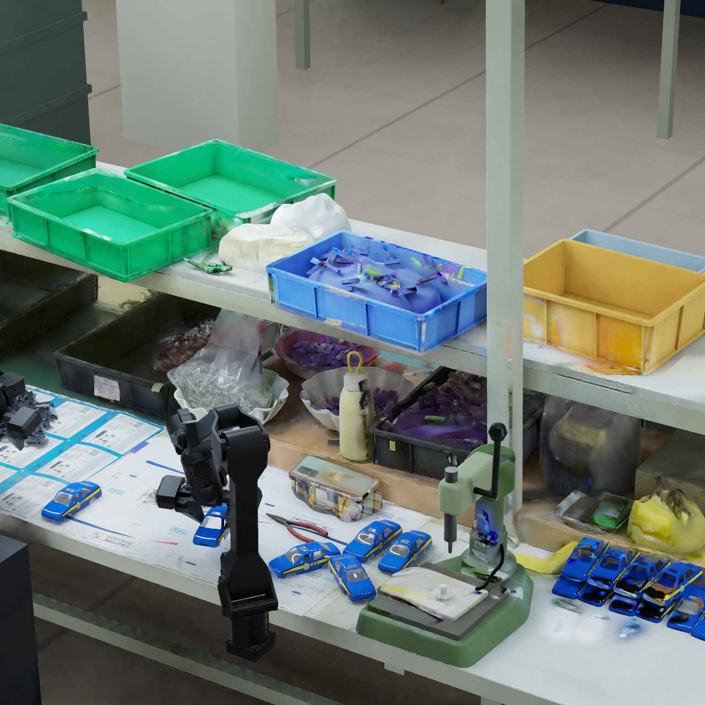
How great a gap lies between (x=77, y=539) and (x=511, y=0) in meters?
1.29

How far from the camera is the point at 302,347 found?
442.7cm

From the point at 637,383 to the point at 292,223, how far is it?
32.85 inches

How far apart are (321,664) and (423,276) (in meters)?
1.20

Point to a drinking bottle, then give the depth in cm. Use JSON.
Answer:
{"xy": [352, 415], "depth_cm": 398.3}

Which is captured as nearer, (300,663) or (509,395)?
(509,395)

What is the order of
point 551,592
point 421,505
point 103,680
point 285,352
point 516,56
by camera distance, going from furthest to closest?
point 103,680 > point 285,352 > point 421,505 > point 551,592 > point 516,56

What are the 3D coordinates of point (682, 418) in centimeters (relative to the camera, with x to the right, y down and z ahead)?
(57.0, 11.4, 361.1)

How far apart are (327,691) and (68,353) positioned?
965mm

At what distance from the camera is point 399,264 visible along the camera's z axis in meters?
4.01

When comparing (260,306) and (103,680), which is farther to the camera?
(103,680)

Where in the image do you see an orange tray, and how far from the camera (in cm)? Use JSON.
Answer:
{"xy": [649, 300], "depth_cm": 388.9}

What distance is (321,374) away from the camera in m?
4.24

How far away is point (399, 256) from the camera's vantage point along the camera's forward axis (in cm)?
400.1

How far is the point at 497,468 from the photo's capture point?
11.278 ft

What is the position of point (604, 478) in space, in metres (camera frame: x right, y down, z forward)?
(0.468, 0.235, 3.885)

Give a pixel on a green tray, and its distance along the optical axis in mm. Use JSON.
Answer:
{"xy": [122, 224], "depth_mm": 4324}

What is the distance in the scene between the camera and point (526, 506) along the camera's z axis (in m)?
3.87

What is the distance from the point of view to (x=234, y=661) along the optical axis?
479.6cm

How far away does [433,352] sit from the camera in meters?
3.85
